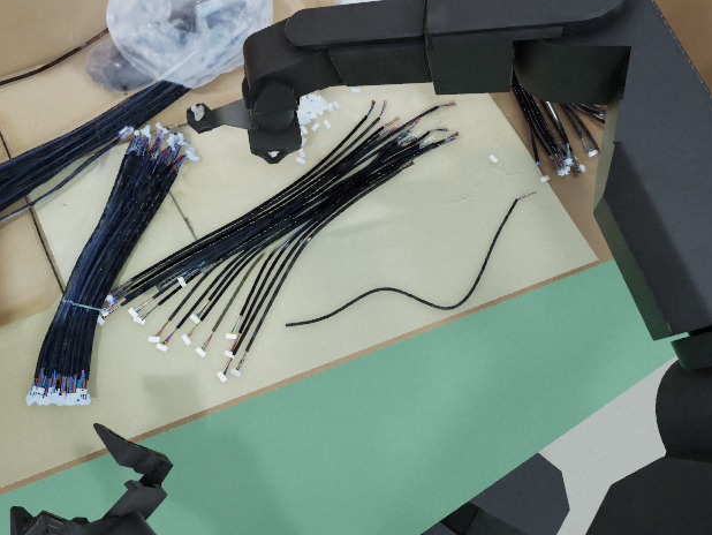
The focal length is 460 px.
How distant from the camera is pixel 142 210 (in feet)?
2.066

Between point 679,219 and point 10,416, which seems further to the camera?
point 10,416

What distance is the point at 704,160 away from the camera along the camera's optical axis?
341 mm

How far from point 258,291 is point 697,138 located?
1.672ft

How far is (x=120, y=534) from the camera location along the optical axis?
406 mm

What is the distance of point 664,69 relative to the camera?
0.365 meters

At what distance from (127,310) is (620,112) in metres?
0.603

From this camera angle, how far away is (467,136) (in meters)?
0.784

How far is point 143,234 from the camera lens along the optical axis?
2.143 feet

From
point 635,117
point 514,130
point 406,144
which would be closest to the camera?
point 635,117

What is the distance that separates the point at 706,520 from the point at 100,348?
0.635 meters

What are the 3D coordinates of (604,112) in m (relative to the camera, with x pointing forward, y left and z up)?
(0.813, -0.431, 0.269)

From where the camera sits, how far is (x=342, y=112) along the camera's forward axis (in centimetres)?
76.2

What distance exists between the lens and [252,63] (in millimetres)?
507

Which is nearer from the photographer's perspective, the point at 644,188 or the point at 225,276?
the point at 644,188

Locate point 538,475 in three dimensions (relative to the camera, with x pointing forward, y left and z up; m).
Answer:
(1.129, -0.448, -0.512)

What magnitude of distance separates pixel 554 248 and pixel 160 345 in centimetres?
61.0
